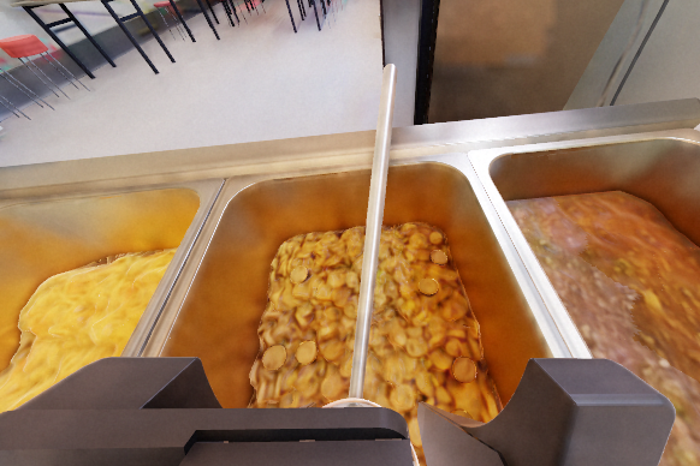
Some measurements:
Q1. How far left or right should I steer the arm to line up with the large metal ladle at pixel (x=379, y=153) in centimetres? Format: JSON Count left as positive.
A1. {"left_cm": -1}

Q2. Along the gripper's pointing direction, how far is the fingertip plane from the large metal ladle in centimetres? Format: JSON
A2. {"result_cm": 19}

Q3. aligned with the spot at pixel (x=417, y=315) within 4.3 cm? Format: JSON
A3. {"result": false}

